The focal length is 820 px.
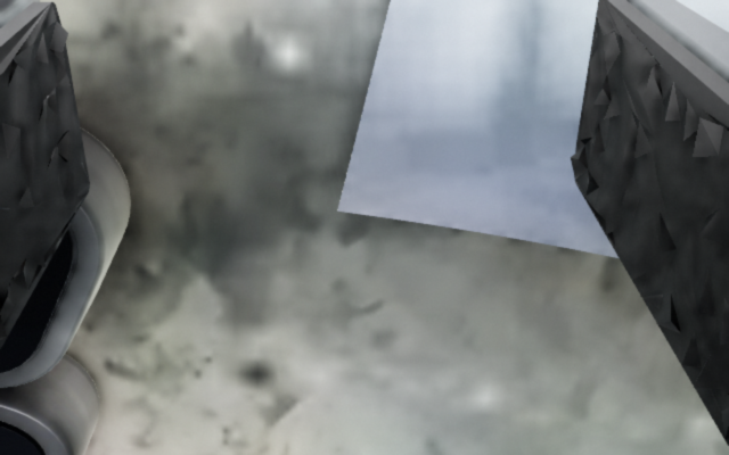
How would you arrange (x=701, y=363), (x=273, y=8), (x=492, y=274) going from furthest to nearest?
(x=492, y=274)
(x=273, y=8)
(x=701, y=363)

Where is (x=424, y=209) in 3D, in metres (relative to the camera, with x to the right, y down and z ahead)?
(0.012, -0.003, 0.160)

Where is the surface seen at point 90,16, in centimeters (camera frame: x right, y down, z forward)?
(-4.8, -3.7, 14.3)

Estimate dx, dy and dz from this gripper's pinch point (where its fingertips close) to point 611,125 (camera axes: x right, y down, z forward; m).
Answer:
(0.029, 0.004, -0.008)

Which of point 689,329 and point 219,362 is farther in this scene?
point 219,362

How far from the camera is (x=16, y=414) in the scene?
0.16 m

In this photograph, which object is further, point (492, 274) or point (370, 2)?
point (492, 274)

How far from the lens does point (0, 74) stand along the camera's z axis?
70 millimetres

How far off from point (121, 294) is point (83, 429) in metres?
0.03

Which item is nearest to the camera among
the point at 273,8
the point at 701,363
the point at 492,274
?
the point at 701,363

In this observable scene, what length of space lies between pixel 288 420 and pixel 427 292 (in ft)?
0.15

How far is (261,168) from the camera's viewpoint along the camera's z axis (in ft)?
0.52

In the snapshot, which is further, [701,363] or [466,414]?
[466,414]

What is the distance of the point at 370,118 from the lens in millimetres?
148

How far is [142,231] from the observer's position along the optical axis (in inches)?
6.47

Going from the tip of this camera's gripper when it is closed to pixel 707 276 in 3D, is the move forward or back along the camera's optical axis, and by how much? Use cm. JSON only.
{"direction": "back", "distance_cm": 3.0}

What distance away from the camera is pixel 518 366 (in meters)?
0.18

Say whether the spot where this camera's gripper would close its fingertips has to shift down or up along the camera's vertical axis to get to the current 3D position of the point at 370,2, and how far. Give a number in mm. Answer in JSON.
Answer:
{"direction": "up", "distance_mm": 25}

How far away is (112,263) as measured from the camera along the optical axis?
0.550 feet

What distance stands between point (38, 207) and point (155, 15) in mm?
74

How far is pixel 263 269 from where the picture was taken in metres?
0.17

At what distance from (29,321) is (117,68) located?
1.90 inches

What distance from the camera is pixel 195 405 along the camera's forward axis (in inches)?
7.37

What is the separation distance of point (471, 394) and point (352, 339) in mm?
32

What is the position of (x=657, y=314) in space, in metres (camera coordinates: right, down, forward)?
(0.026, 0.008, 0.073)

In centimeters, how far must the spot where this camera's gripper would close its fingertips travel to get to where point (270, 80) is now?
6.0
